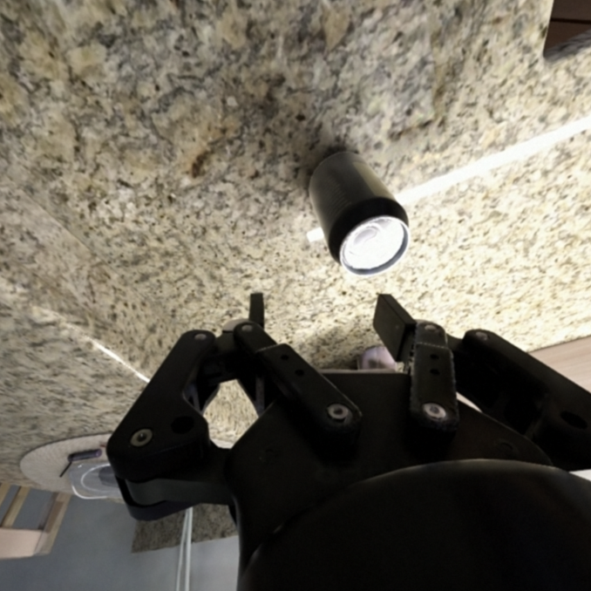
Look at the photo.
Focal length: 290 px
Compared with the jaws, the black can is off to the right.
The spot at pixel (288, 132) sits 19.4 centimetres from the gripper's fingertips.
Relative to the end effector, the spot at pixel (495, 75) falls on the right.
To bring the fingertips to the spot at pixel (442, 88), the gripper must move 13.0 centimetres to the right, 13.1 centimetres up and 16.3 centimetres forward.
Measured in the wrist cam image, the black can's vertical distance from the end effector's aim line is 4.1 centimetres up.
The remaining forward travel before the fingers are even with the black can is 7.4 centimetres.
